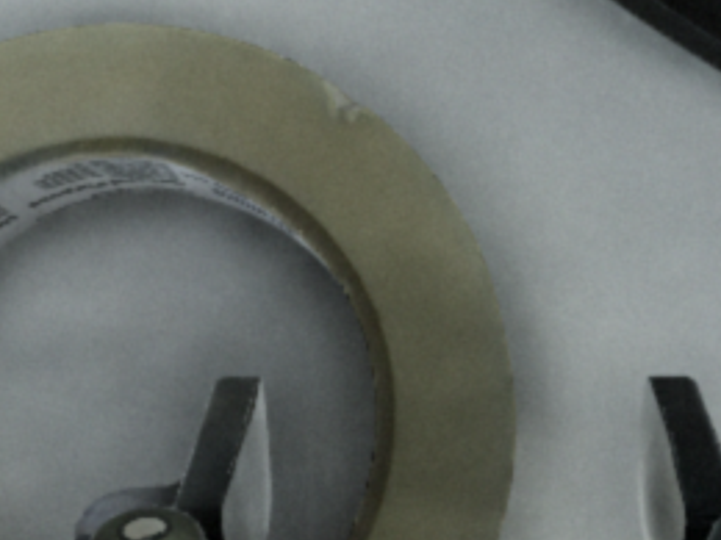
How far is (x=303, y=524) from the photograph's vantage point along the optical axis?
20.9 cm

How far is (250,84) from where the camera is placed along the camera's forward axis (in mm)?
196

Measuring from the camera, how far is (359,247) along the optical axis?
0.625 ft

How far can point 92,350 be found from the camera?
21.6cm

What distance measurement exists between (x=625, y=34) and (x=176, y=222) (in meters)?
0.081

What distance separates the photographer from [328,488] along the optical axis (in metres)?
0.210

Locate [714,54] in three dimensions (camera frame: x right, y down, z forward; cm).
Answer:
(5.4, -3.3, 20.1)

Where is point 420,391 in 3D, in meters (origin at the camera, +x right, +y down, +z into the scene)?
(0.008, 0.017, 0.186)

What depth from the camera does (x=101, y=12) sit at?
0.742ft

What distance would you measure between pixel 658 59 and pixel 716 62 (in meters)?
0.018

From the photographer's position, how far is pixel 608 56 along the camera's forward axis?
0.718 feet

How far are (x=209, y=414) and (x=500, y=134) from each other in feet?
0.243

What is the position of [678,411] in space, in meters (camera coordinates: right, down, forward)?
(0.042, 0.019, 0.170)

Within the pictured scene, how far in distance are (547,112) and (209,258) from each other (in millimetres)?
61

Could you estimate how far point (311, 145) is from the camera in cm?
19.3

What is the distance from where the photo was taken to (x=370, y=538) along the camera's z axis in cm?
18.3
